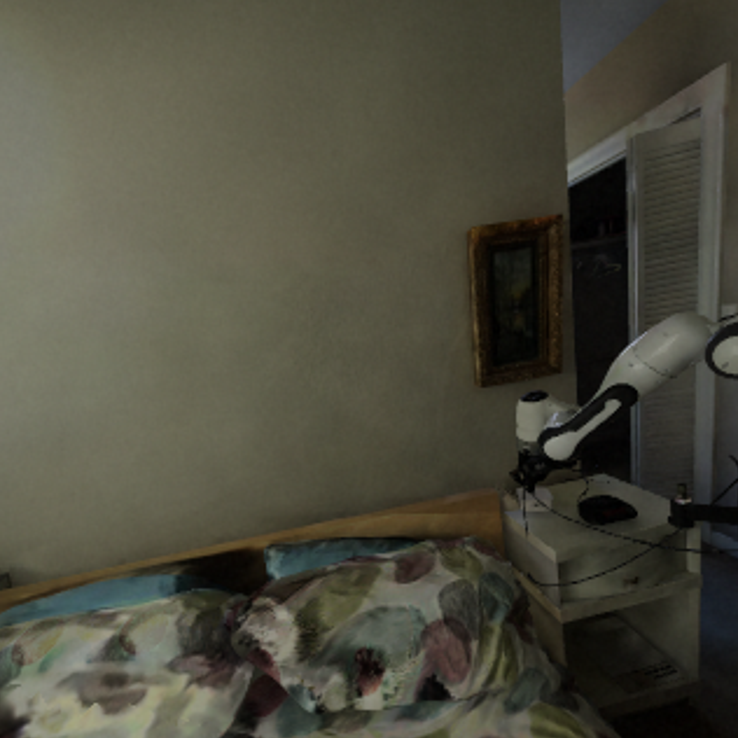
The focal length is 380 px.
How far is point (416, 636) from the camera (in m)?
0.935
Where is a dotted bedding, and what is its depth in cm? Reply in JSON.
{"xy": [461, 594], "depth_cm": 99.7}
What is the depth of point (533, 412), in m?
1.040
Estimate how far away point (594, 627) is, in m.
1.440
